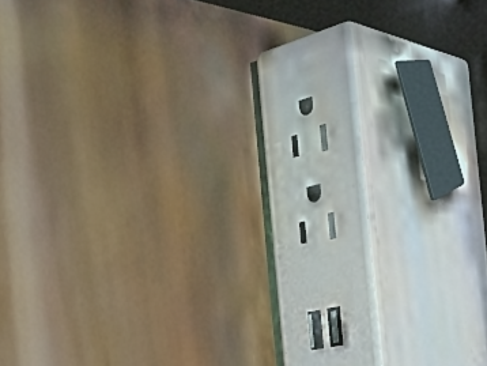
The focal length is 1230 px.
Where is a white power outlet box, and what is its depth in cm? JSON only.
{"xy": [373, 255], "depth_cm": 39.8}
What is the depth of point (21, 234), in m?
0.350
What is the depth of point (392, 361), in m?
0.399
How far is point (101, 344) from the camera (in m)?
0.368
